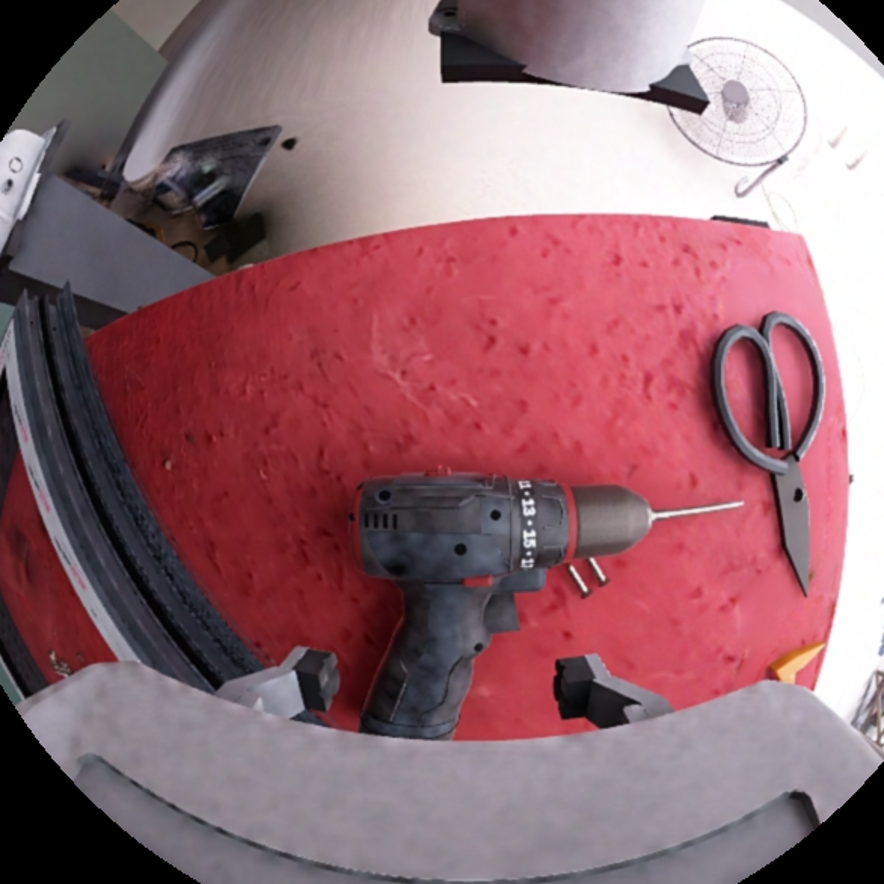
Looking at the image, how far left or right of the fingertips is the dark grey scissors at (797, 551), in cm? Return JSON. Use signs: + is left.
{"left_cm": -25.0}

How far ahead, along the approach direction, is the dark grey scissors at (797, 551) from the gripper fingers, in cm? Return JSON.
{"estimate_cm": 7.7}

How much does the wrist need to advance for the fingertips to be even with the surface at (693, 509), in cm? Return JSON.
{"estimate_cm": 5.6}

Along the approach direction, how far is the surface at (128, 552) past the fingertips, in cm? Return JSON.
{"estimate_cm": 5.8}

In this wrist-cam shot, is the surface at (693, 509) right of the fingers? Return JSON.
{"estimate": true}

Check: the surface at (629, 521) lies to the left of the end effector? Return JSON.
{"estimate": false}

